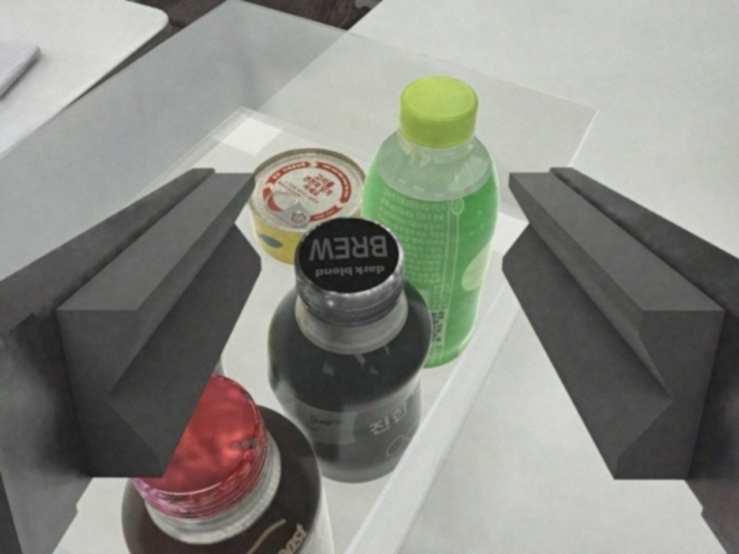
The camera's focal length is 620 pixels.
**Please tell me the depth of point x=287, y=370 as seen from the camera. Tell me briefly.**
I'd say 23.1 cm.

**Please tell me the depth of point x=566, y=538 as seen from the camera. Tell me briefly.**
I'd say 28.3 cm.

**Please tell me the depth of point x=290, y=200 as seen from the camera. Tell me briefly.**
I'd say 37.7 cm.

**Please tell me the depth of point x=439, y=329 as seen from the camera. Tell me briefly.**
I'd say 30.5 cm.

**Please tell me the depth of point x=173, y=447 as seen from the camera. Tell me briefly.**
I'd say 6.8 cm.

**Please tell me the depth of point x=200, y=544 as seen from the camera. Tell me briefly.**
I'd say 18.0 cm.

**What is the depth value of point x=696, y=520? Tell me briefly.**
28.7 cm or so.

